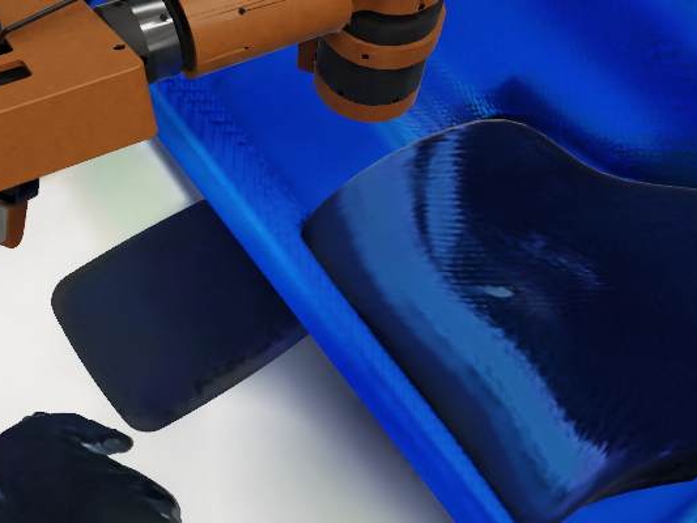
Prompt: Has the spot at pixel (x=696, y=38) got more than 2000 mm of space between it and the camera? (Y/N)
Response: N

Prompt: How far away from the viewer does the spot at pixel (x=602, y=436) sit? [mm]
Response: ~636 mm

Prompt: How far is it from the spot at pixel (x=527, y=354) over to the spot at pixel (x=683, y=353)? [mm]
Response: ~107 mm

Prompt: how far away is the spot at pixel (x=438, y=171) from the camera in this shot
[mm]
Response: ~713 mm

